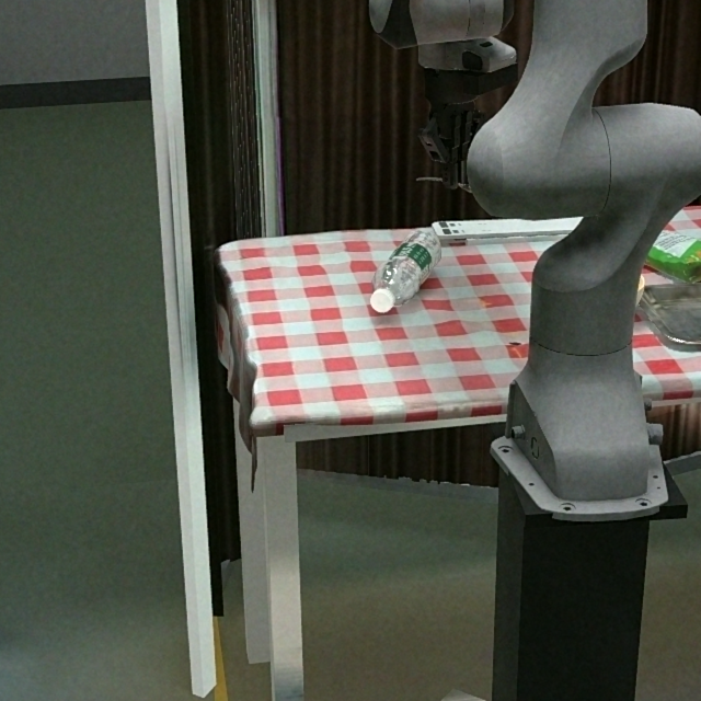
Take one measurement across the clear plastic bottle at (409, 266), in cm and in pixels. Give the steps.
Real span ≈ 5.9 cm
Opposite edges: (391, 254), (425, 278)
Span in pixels = sqrt((425 - 391)^2 + (278 - 254)^2) = 42 px
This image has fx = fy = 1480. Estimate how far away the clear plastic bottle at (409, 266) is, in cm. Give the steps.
Distance = focal length * real span / span in pixels = 1480 * 5.9 / 42 = 207.9 cm
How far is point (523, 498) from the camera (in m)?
1.547
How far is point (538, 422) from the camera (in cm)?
156.2
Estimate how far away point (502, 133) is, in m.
1.459
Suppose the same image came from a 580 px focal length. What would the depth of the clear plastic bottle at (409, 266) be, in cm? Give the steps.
Distance = focal length * real span / span in pixels = 580 * 5.9 / 42 = 81.5 cm
